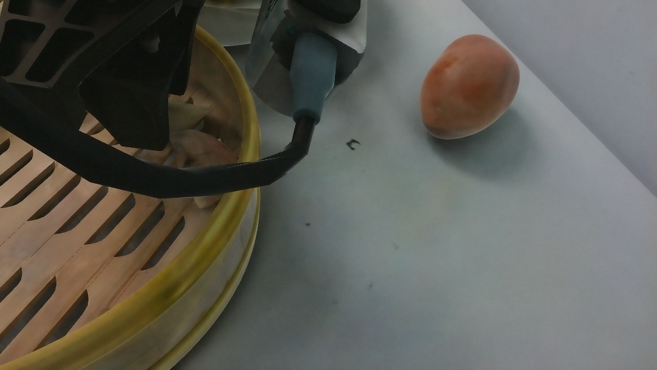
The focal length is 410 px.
Input: Does the potato seen at 473,100 lie beyond 30 cm of the camera?
(A) No
(B) Yes
Output: (A)
Input: What's the range from the camera to the surface at 259,45?
(A) 10.1 cm
(B) 4.9 cm
(C) 20.6 cm
Output: (A)
Input: how far the surface at 163,33 from the potato seen at 473,100
(A) 5.5 cm
(B) 10.0 cm
(C) 3.0 cm
(D) 18.2 cm
Output: (D)
Input: Would you say the surface at 385,353 lies more than 40 cm from where the camera is?
(A) No
(B) Yes
Output: (A)
Input: hey which is further back, the surface at 321,143 or the surface at 239,94
(A) the surface at 239,94
(B) the surface at 321,143
Output: (B)
Input: Tell me the distance from the viewpoint to the surface at 619,237.
(A) 27.3 cm
(B) 38.3 cm
Output: (A)
